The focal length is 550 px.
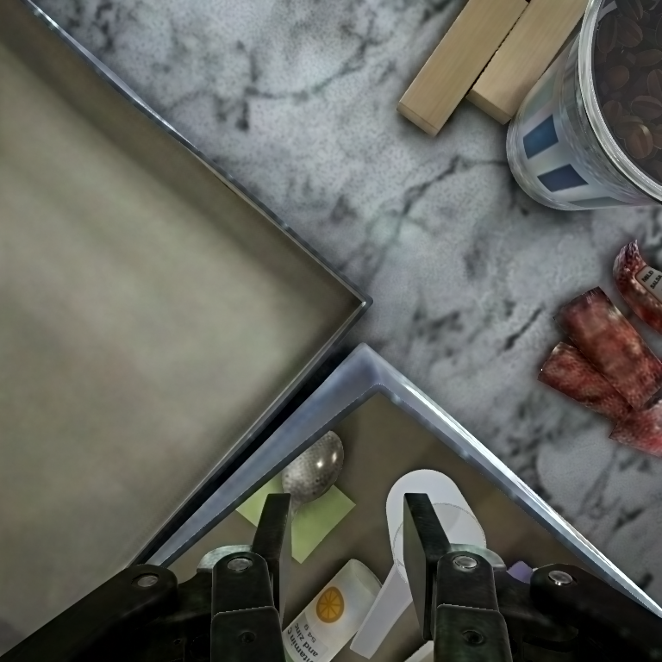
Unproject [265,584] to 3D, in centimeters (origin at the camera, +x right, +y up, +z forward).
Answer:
(-1.3, -5.1, 10.9)

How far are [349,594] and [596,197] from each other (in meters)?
0.229

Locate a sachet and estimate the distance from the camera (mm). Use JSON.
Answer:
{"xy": [583, 313], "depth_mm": 297}

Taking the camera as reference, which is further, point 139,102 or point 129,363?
point 129,363

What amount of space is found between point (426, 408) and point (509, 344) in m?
0.110

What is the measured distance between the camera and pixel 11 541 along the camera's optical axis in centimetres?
31.9

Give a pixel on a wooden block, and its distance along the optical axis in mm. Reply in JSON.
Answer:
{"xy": [459, 53], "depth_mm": 274}

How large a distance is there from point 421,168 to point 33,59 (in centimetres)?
21.4

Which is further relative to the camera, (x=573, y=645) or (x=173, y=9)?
(x=173, y=9)

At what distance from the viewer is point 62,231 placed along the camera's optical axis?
0.297m

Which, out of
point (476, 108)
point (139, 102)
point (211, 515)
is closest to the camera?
point (211, 515)

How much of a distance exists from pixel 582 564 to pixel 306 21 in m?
0.339

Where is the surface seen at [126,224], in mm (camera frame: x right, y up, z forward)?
(-111, 58, 297)

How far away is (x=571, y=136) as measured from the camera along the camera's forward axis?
20.4cm

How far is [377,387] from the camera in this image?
0.190m

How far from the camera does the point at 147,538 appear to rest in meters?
0.318

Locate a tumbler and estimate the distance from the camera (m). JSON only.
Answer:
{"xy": [546, 140], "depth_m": 0.228}

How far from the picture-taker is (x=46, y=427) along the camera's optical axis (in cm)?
31.0

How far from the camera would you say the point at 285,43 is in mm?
289

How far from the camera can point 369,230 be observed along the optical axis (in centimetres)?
30.0
